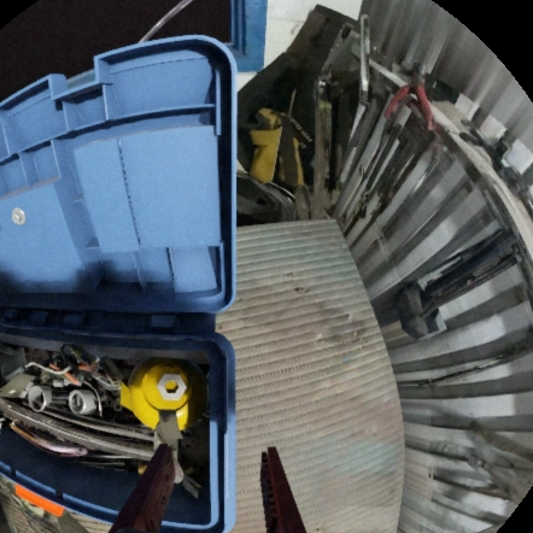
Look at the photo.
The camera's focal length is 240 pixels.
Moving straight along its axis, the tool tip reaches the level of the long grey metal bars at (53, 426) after 74 mm.
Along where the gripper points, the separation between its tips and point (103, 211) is 33 mm.
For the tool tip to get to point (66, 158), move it 98 mm to the left, 168 mm up and 20 mm forward.
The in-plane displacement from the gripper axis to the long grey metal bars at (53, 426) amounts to 178 mm to the left and 55 mm down.
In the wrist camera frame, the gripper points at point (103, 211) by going up.
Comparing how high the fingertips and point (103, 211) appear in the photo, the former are lower.
